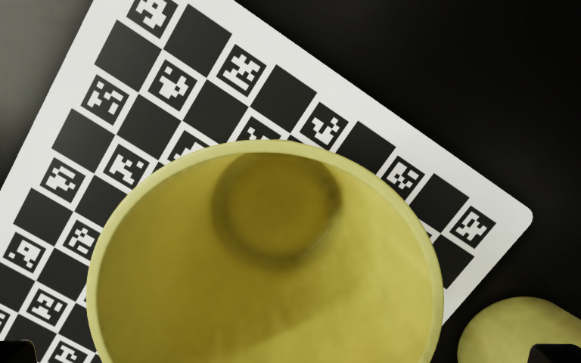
(1) Between the surface at column 329, row 234 and the surface at column 181, row 84, how far is it? Answer in millimetres.
Solution: ~87 mm
(2) Are the camera and the surface at column 466, row 212 more than 100 mm apart? Write 1 for yes and 0 for no.
Solution: 1
(3) So how far away from us is the surface at column 529, row 327 in this picture? Answer in millimetres.
Solution: About 149 mm.
(4) The surface at column 164, row 334 or the surface at column 181, row 84: which one is nearer the camera?
Solution: The surface at column 164, row 334 is closer to the camera.
(5) What's the camera depth reading for the surface at column 188, row 312? Answer in millimetres.
Solution: That's 113 mm.
(6) Depth reading at the surface at column 468, row 125? Answer in millimetres.
Solution: Maybe 155 mm.
(7) How much distance separates the camera from the surface at column 329, row 234? Answer in millimetres.
Solution: The camera is 155 mm from the surface at column 329, row 234.
